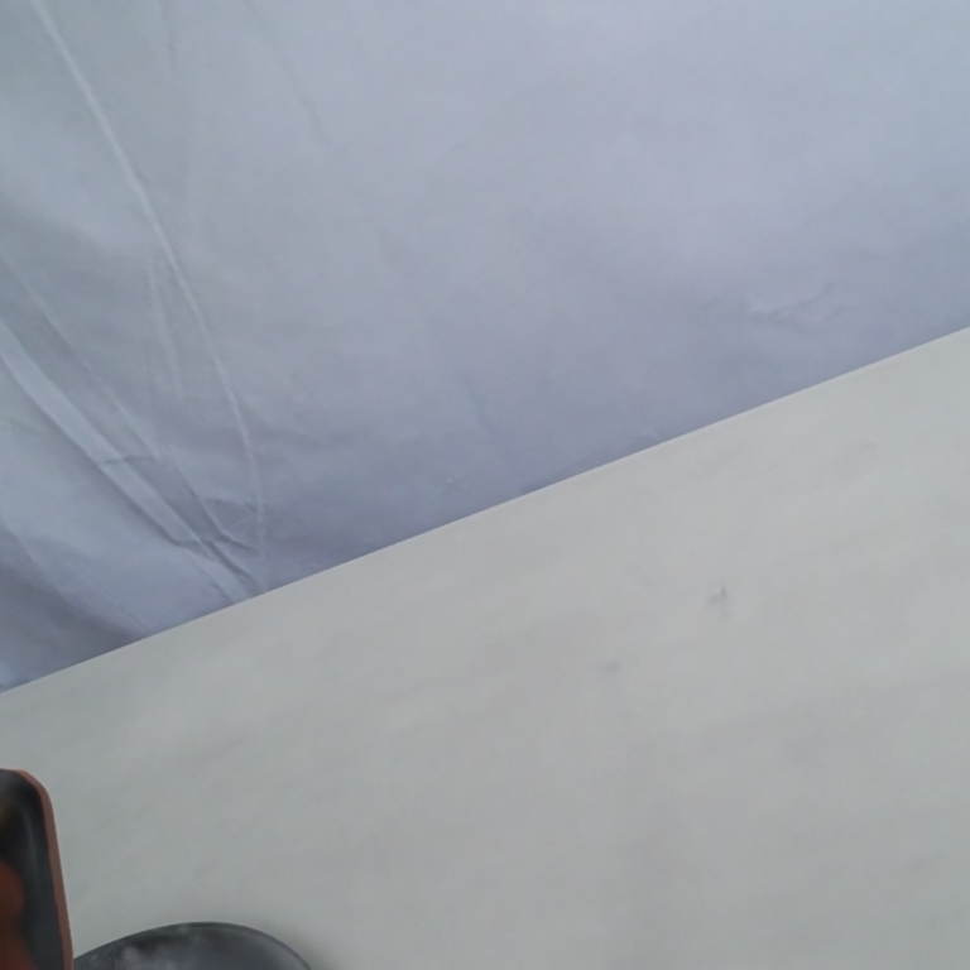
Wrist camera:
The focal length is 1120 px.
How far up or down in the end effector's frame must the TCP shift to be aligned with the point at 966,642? down by 0.136 m
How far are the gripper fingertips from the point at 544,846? ~0.346 m
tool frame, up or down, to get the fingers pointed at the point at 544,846 down
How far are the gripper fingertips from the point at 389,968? ~0.347 m
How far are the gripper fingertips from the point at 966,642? ~0.362 m
